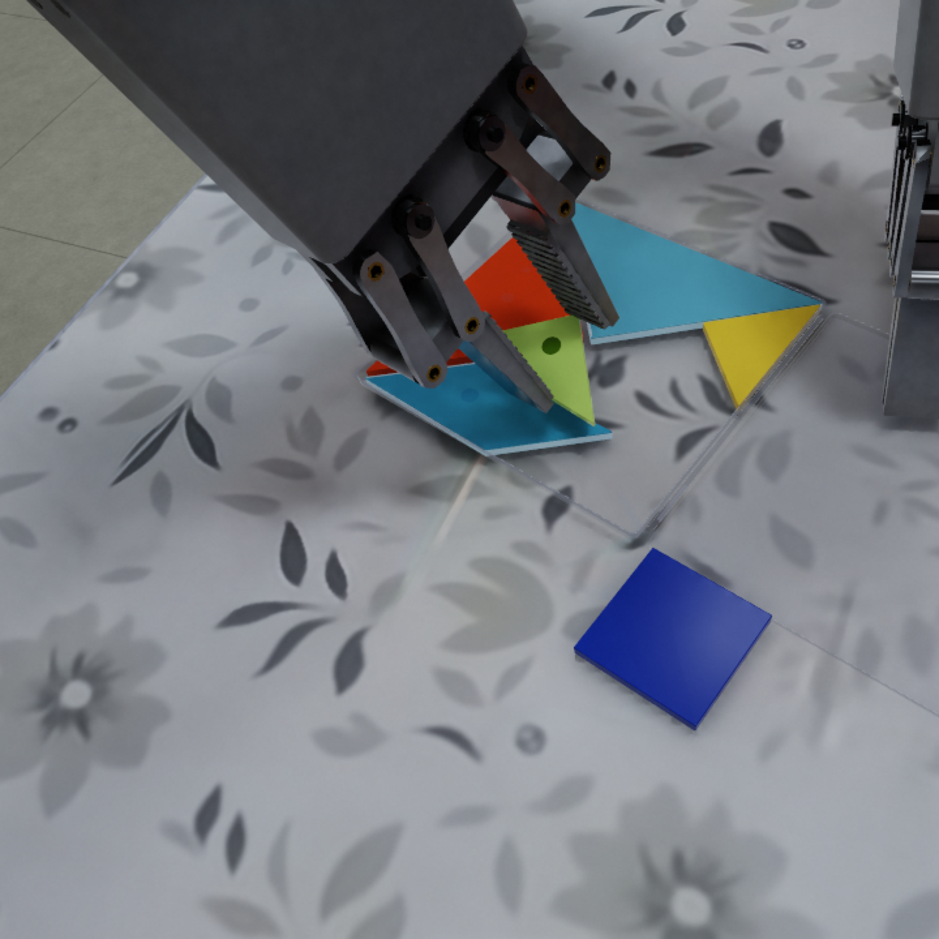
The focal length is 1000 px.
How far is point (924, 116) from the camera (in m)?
0.29
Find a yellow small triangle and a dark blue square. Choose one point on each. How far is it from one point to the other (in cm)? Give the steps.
Yellow small triangle: pixel (757, 343), depth ~ 41.6 cm
Dark blue square: pixel (680, 634), depth ~ 34.2 cm
Offset in the image plane ~ 11.6 cm
Depth offset = 41.6 - 34.2 = 7.4 cm
Total distance = sqrt(offset in the image plane**2 + depth offset**2) = sqrt(11.6**2 + 7.4**2) = 13.8 cm
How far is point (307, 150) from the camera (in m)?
0.26
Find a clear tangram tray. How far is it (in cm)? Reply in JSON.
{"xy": [856, 562], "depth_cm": 35.6}
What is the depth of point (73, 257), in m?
1.68
